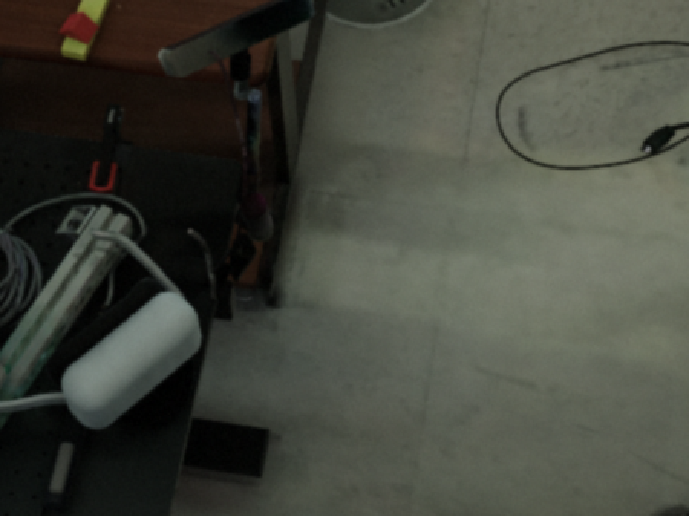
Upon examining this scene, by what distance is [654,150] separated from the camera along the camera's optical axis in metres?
3.16

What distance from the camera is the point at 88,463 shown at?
220.0cm

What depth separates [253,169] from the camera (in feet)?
7.41

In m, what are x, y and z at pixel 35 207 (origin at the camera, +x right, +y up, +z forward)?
(-0.359, 0.059, 2.326)

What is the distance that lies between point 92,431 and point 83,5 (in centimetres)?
53.1

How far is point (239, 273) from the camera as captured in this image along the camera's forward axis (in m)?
2.30

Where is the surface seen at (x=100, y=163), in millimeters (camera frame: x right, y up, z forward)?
(-285, 111, 2334)

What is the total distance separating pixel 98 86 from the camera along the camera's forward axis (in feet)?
10.47

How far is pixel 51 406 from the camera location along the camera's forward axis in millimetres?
2219

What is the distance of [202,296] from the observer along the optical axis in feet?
7.51

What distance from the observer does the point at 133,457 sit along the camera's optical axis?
7.226 feet
